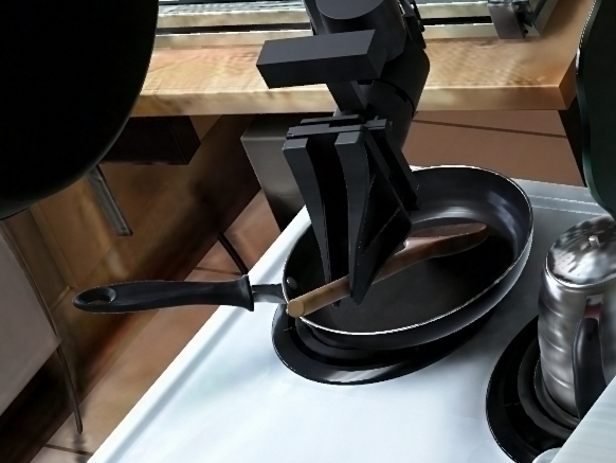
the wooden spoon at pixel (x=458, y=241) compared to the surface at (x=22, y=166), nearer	the surface at (x=22, y=166)
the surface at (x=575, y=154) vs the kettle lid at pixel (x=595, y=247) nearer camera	the kettle lid at pixel (x=595, y=247)
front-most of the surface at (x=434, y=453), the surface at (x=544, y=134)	the surface at (x=434, y=453)
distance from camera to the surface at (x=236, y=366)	2.47 m
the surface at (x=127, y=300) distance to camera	2.43 m
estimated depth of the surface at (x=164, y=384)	2.47 m
